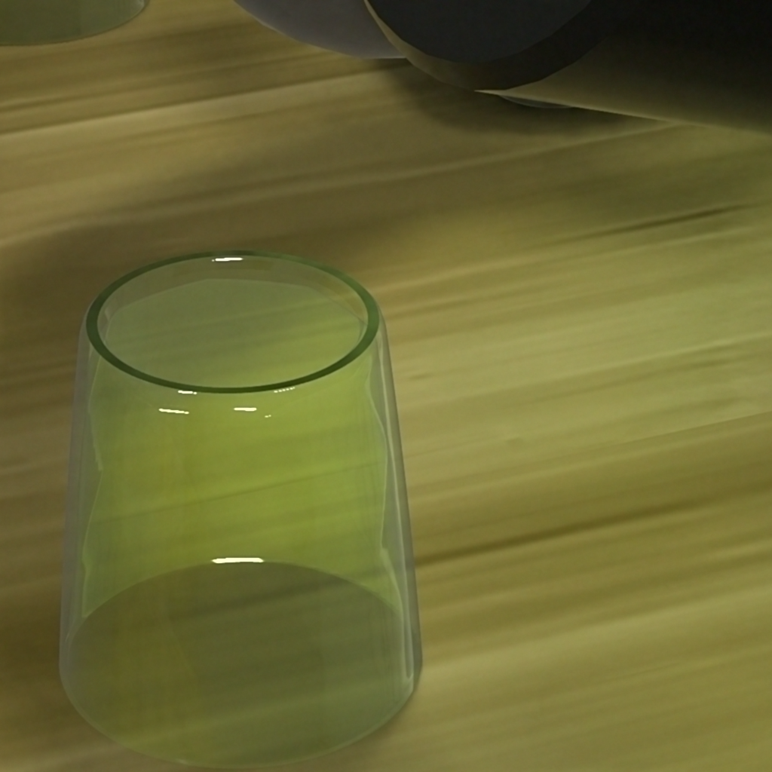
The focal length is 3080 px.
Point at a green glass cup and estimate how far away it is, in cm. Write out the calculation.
Position in the image: (215, 511)
Endpoints: (240, 250), (240, 768)
Span in the image = 768 - 250 = 518 px
True span ≈ 9.9 cm
Distance from the camera = focal length · true span / span in the image = 3080 · 9.9 / 518 = 58.9 cm
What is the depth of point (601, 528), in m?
0.65
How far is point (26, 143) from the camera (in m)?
0.81
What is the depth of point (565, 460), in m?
0.67
